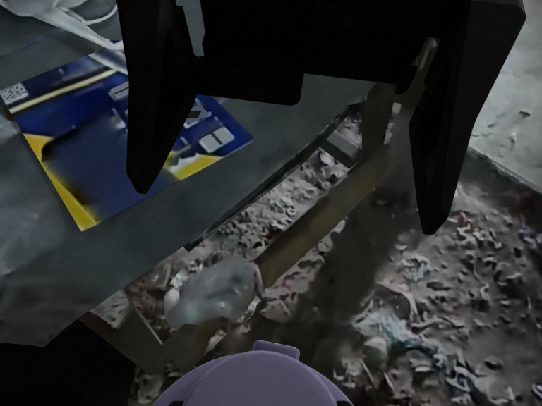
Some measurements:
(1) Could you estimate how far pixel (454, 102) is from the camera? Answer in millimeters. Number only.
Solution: 133
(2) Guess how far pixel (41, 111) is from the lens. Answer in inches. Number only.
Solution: 15.4
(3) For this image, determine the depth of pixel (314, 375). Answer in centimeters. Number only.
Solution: 9.3
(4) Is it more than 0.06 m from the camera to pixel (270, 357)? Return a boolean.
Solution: true
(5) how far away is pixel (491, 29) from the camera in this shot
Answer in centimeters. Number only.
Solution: 13.5
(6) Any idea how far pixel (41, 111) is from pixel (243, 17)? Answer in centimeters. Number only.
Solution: 29.0
